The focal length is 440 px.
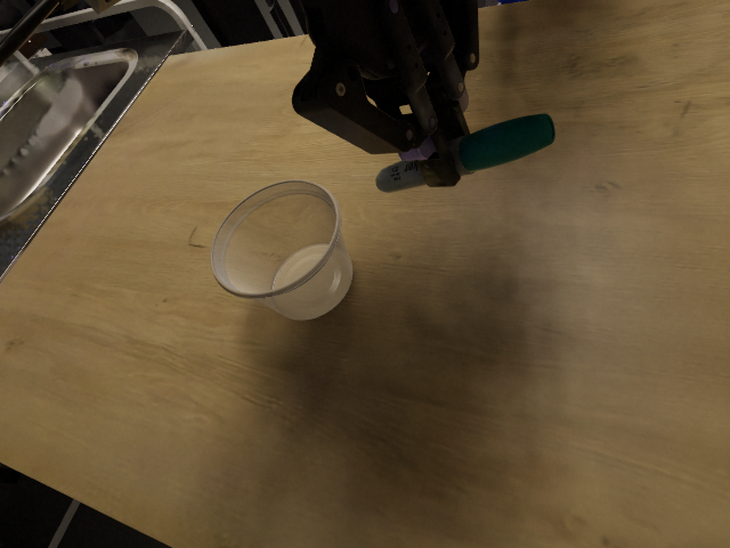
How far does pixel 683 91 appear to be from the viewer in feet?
1.290

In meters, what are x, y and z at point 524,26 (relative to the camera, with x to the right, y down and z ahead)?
(0.185, -0.288, 0.511)

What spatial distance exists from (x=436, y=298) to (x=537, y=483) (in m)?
0.151

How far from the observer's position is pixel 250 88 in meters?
0.639

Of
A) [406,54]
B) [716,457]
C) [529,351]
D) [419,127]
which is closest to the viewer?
[406,54]

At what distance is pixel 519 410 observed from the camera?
0.302 metres

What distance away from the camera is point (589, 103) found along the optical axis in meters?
0.421

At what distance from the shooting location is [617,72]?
430 millimetres

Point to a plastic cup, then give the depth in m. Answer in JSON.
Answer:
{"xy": [254, 251], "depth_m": 0.412}

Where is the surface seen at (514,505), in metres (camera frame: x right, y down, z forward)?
(0.094, 0.144, 0.275)

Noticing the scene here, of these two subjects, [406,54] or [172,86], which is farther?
[172,86]

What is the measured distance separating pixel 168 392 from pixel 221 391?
0.059m

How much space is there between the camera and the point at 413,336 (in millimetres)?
356

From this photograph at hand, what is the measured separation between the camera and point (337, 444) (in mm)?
330

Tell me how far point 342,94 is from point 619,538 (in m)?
0.282

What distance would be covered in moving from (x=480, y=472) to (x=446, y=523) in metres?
0.039

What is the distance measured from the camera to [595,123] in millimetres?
406

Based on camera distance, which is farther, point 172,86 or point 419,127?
point 172,86
